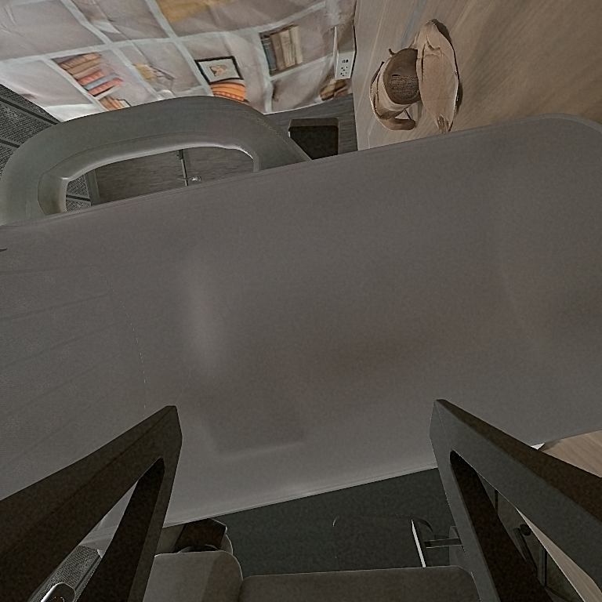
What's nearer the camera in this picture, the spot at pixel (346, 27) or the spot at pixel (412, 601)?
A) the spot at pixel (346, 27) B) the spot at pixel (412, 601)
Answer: B)
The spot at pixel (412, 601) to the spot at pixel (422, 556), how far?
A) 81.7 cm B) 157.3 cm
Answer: B)
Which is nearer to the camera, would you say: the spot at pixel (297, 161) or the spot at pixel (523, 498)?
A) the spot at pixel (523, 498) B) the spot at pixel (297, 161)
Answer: A)
